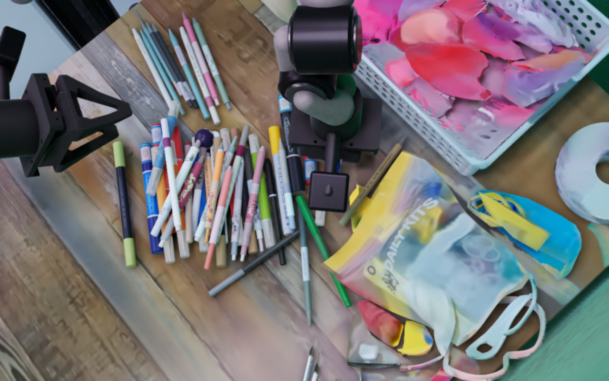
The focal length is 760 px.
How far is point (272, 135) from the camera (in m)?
0.983
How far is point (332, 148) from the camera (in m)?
0.814
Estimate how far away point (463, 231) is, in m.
0.882
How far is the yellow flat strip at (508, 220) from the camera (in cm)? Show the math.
Physical span ≈ 8.4 cm
Edge pixels: (484, 206), (544, 242)
Span in pixels = sqrt((544 - 484)^2 + (242 - 206)^2) = 70 px
Distance from the camera = focal length * physical span / span in pixels = 760 * 8.4 / 70 = 91.2 cm
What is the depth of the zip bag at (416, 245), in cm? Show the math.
Physical span ≈ 19.3 cm
Edge pixels: (365, 209), (497, 304)
Span in pixels = sqrt((497 - 365)^2 + (304 - 209)^2) = 163 px
Distance from the camera = focal length * physical span / span in pixels = 760 * 19.3 / 163 = 90.0 cm
